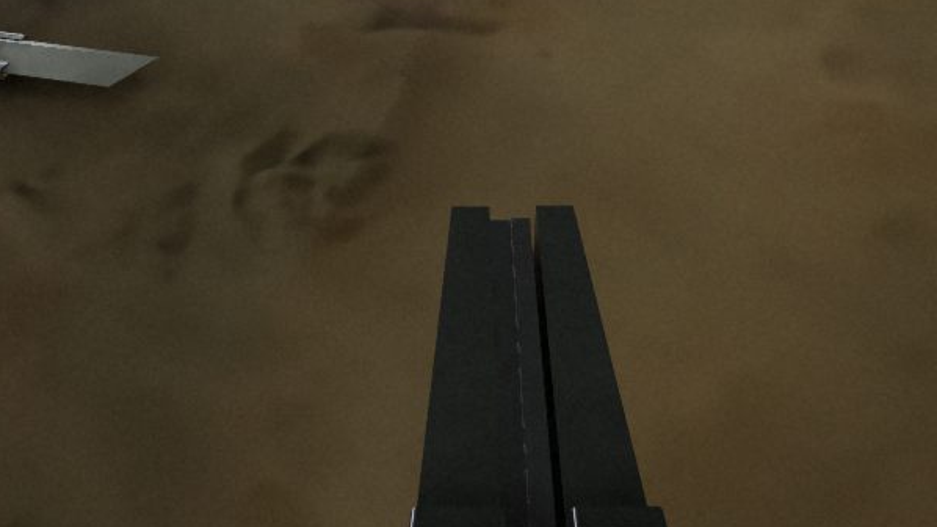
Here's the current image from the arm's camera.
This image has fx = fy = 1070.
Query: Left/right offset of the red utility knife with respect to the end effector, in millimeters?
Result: Left: 169 millimeters
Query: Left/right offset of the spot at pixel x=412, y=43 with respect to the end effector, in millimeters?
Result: Left: 22 millimeters
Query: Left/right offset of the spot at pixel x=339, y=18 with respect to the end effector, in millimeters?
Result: Left: 50 millimeters
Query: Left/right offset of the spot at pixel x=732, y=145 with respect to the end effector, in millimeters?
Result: Right: 76 millimeters
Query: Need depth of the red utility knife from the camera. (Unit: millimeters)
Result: Approximately 393 millimeters
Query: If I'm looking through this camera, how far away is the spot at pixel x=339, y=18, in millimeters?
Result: Approximately 395 millimeters
